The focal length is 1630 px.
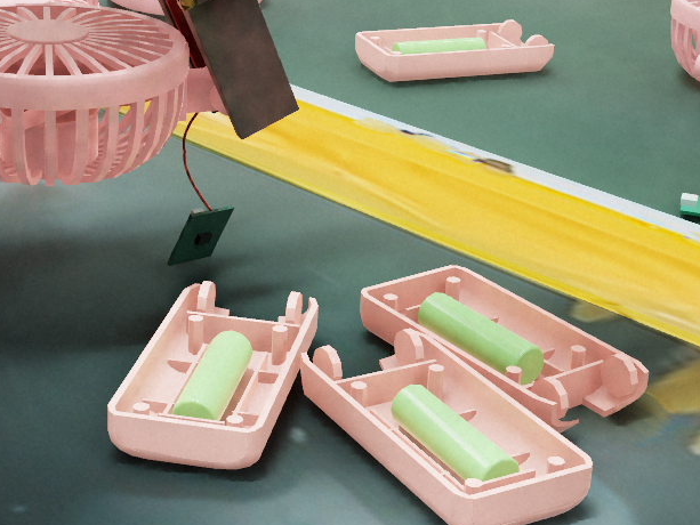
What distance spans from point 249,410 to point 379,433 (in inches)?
2.04

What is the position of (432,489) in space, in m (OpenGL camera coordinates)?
(0.023, -0.062, -0.449)

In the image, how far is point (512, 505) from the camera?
445mm

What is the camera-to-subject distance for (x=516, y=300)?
556 millimetres

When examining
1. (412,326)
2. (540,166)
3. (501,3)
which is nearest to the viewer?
(412,326)

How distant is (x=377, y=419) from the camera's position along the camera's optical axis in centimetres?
49.5

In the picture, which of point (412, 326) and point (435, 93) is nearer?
point (412, 326)

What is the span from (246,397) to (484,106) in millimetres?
335

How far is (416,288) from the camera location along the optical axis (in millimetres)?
570

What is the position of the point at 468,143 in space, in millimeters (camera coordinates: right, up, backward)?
(54, 55, -748)

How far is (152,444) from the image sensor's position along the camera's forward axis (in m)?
0.470

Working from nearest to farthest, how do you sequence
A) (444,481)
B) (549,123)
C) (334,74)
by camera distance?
1. (444,481)
2. (549,123)
3. (334,74)

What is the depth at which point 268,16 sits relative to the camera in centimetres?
93.2

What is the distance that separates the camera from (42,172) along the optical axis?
0.539m

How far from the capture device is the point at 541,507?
451 millimetres

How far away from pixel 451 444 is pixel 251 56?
0.158 m

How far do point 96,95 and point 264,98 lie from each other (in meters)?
0.074

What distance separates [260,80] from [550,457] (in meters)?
0.172

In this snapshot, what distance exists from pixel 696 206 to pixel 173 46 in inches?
9.81

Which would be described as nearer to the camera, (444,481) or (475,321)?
(444,481)

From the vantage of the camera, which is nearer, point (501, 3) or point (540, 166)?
point (540, 166)

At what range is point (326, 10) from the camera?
95.1 centimetres

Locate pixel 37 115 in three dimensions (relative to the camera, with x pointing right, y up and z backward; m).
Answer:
(-0.100, 0.047, -0.519)
